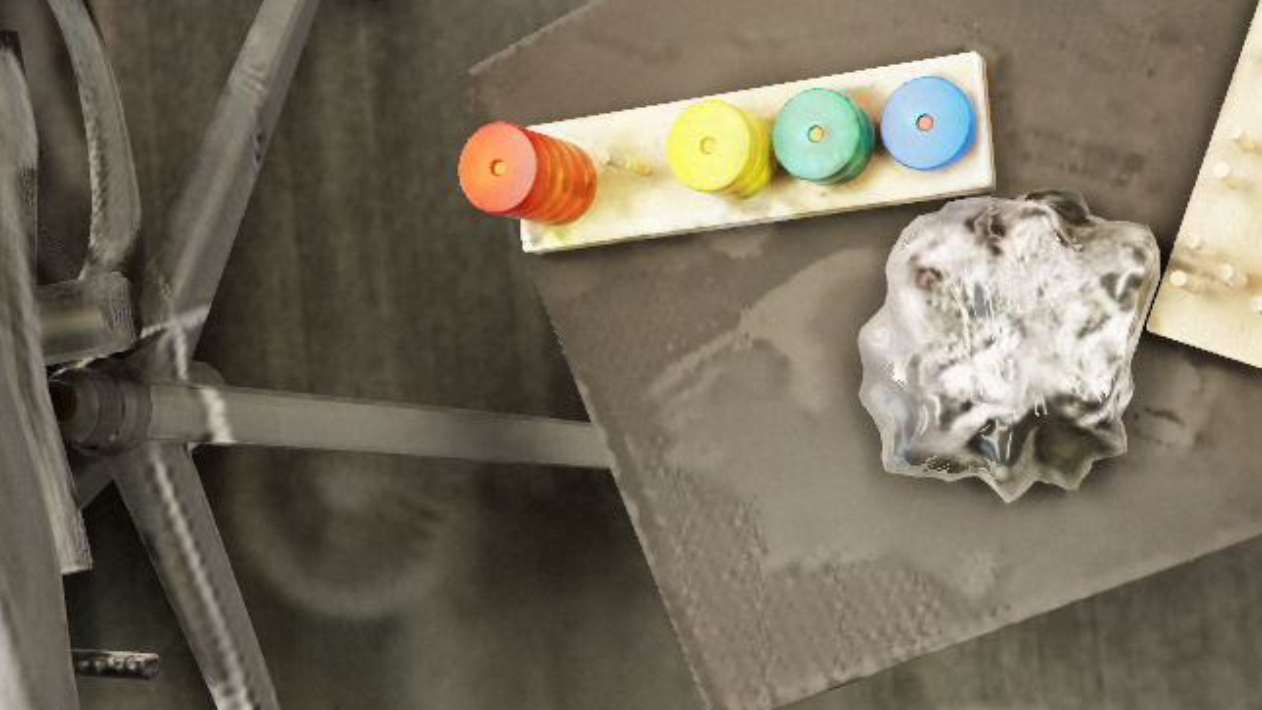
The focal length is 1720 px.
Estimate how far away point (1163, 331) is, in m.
0.635
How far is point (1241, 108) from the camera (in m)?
0.626
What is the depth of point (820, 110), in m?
0.664
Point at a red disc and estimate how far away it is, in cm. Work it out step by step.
Pixel: (505, 188)
Opposite edges: (504, 123), (504, 215)
Size in the image = 215 - 123 = 92 px
Physical size ≈ 3.6 cm
Depth = focal length * physical size / size in the image = 1720 * 3.6 / 92 = 67.3 cm
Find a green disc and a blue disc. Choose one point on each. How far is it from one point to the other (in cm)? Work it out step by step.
Green disc: pixel (824, 106), depth ≈ 66.3 cm
Blue disc: pixel (951, 143), depth ≈ 65.5 cm
Gap across the image ≈ 5.1 cm
Depth gap = 66.3 - 65.5 = 0.8 cm
Distance = sqrt(gap across the image^2 + depth gap^2) = sqrt(5.1^2 + 0.8^2) = 5.2 cm
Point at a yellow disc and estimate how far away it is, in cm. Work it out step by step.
Pixel: (717, 178)
Opposite edges: (713, 99), (713, 195)
Size in the image = 195 - 99 = 96 px
Physical size ≈ 3.7 cm
Depth = focal length * physical size / size in the image = 1720 * 3.7 / 96 = 66.3 cm
